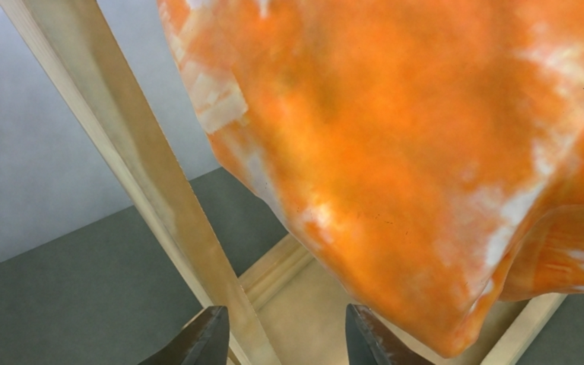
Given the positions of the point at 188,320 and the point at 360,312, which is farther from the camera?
the point at 188,320

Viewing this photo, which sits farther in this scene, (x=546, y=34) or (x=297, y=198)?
(x=297, y=198)

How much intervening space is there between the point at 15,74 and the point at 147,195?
0.41 metres

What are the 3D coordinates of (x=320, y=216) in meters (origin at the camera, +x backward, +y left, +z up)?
(-0.252, -0.015, -0.018)

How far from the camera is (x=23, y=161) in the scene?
555mm

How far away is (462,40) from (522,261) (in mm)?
152

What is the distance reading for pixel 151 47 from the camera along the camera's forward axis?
0.53 metres

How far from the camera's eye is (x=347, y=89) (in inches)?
8.93

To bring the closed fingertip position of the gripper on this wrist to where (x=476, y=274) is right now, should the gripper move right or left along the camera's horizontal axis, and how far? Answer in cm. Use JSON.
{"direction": "right", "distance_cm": 8.0}

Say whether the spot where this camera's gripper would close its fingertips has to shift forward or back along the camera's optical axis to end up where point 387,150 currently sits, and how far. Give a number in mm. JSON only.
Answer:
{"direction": "forward", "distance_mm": 86}

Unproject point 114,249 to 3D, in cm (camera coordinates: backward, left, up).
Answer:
(-61.7, 22.6, -8.6)

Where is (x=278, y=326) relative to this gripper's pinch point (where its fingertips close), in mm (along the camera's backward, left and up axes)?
(-363, 11, -115)

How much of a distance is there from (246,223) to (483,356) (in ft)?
0.99

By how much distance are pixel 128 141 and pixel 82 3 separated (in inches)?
1.75

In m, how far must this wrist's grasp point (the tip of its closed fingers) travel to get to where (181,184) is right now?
0.07

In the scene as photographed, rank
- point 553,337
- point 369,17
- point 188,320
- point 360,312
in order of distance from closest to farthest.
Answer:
1. point 360,312
2. point 369,17
3. point 553,337
4. point 188,320

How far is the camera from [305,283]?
1.742 feet

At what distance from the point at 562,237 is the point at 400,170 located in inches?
4.19

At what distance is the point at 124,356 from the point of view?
0.52 metres

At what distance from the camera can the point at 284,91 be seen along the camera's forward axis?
0.823 feet

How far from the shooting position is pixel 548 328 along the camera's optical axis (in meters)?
0.46

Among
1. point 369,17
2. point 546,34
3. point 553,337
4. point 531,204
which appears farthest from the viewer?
point 553,337

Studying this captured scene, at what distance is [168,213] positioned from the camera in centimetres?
18.3

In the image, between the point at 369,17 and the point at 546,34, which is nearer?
the point at 546,34

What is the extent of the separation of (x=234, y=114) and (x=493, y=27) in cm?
13.9

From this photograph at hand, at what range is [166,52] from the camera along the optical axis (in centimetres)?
53.7

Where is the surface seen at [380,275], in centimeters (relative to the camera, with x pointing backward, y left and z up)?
(-24.6, -4.5, -4.7)
